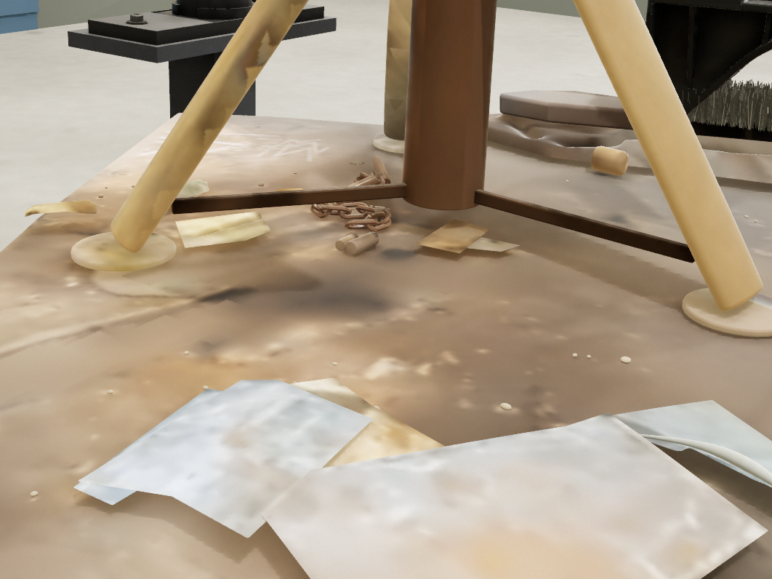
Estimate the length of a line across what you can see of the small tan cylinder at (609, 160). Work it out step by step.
Actual span ≈ 2.0 cm
Edge pixels: (591, 156), (627, 165)
Apparent span = sqrt((627 - 591)^2 + (165 - 156)^2) = 37 px
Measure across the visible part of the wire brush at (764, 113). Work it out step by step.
Actual span ≈ 3.1 cm
Edge pixels: (762, 141), (767, 85)
Apparent span = sqrt((767 - 762)^2 + (141 - 85)^2) = 56 px
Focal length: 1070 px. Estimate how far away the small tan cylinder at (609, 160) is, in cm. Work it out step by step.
Distance from the camera = focal length * actual span / apparent span = 1070 * 2.0 / 37 = 57.8 cm
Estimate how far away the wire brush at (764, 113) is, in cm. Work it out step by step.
Distance from the camera = focal length * actual span / apparent span = 1070 * 3.1 / 56 = 59.2 cm
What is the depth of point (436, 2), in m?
0.444
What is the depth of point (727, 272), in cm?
39.8
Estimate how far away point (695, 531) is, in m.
0.264
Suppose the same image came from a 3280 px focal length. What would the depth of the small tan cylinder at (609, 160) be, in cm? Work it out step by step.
Distance from the camera = focal length * actual span / apparent span = 3280 * 2.0 / 37 = 177.3 cm
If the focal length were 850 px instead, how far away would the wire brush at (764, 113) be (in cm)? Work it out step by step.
Distance from the camera = focal length * actual span / apparent span = 850 * 3.1 / 56 = 47.1 cm
